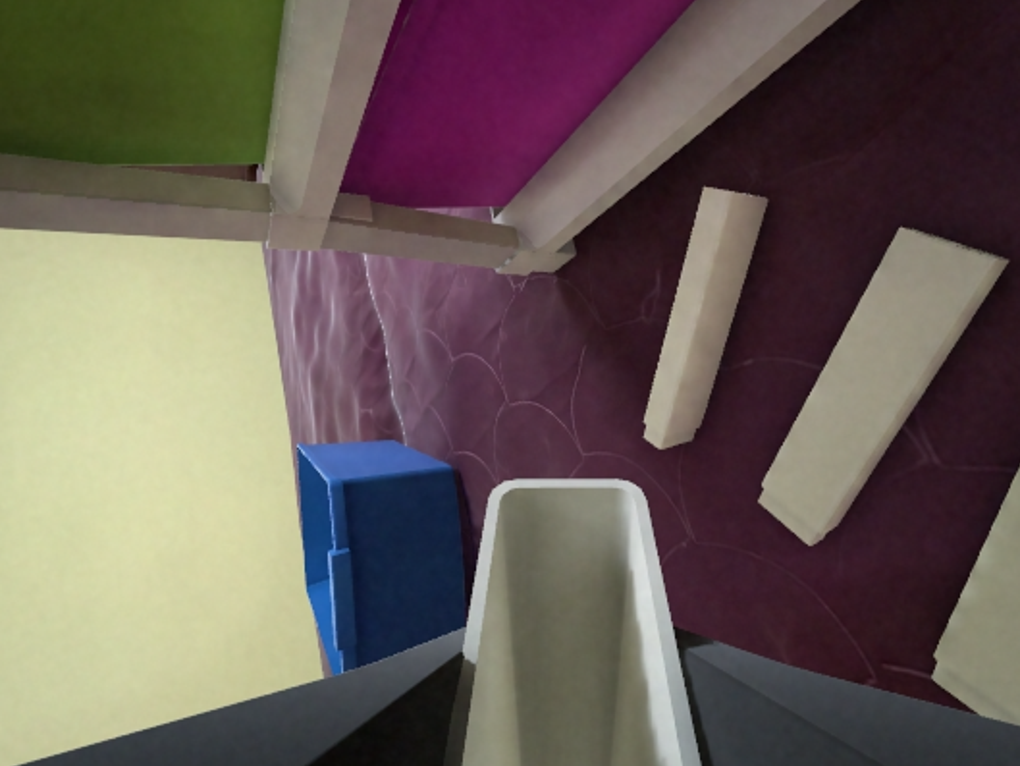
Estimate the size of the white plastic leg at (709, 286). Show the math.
Physical size ≈ 16.0 cm
Endpoints: (663, 449), (736, 193)
Size in pixels = √((736 − 663)² + (449 − 193)²) = 266 px
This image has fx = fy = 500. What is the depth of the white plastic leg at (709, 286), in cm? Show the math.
Depth = focal length × physical size ÷ size in pixels = 500 × 16.0 ÷ 266 = 30.1 cm
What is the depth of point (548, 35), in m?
0.25
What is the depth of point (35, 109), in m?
0.22
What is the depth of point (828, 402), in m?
0.25
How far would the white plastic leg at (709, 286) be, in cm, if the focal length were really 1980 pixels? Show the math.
Depth = focal length × physical size ÷ size in pixels = 1980 × 16.0 ÷ 266 = 119.1 cm
